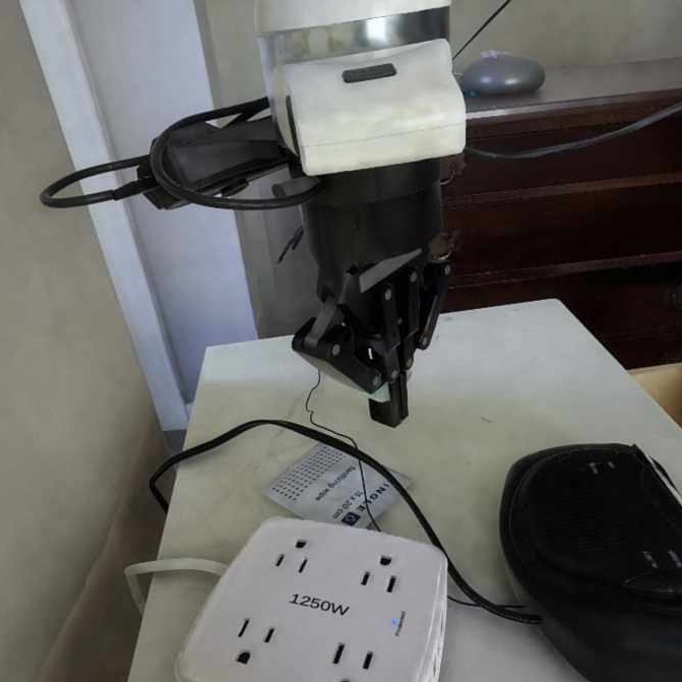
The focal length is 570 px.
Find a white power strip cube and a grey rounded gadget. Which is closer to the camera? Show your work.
White power strip cube: pixel (290, 677), depth ≈ 23.0 cm
Grey rounded gadget: pixel (520, 78), depth ≈ 105.3 cm
Depths: 23.0 < 105.3
Closer: white power strip cube
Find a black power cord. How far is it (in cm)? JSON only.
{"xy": [316, 434], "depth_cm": 36.2}
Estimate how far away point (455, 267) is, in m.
1.142
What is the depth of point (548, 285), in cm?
117.5
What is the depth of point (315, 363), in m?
0.317
